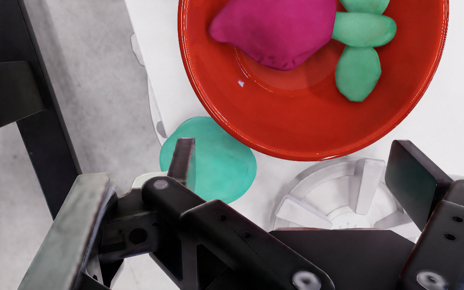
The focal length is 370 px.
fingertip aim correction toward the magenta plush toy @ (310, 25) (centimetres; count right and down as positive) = [+2, -5]
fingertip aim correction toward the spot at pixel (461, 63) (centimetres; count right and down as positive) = [+17, +0]
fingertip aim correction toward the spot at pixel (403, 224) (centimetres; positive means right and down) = [+12, +12]
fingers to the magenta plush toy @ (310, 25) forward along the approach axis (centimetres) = 7
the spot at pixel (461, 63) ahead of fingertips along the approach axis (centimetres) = 15
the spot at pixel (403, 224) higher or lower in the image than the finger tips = lower
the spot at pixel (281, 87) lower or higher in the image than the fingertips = higher
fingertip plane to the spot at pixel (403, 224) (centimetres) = 9
